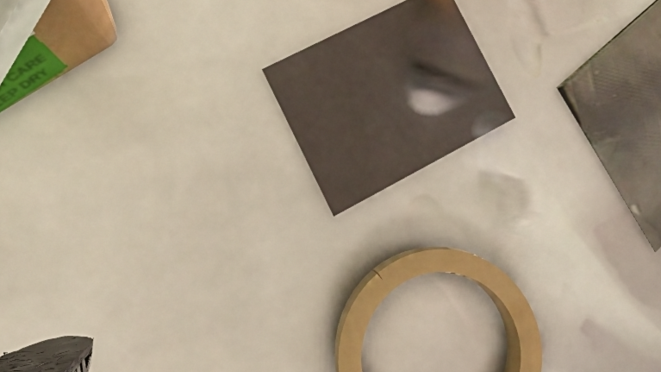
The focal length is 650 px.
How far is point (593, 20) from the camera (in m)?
0.365
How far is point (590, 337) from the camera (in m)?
0.334
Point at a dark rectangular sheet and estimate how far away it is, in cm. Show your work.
Position in the image: (382, 70)
Endpoints: (297, 142), (480, 51)
Apparent size = √((480 − 297)² + (142 − 51)²) = 204 px
Physical size ≈ 10.8 cm
Distance from the camera = focal length × physical size / apparent size = 650 × 10.8 / 204 = 34.4 cm
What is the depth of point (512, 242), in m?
0.337
